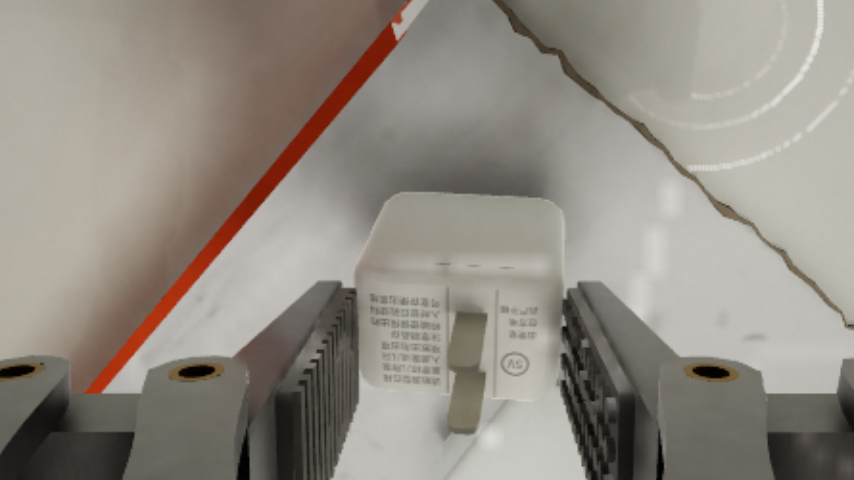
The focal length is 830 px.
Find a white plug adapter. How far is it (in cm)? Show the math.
Location: (459, 262)
Endpoints: (357, 309), (562, 319)
Size in pixels = √((562 − 357)² + (319 − 309)²) = 205 px
Physical size ≈ 3.7 cm
Distance = focal length × physical size / size in pixels = 830 × 3.7 / 205 = 15.0 cm
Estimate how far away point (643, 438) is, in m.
0.095
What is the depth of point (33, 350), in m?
0.229
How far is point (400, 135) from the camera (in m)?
0.187
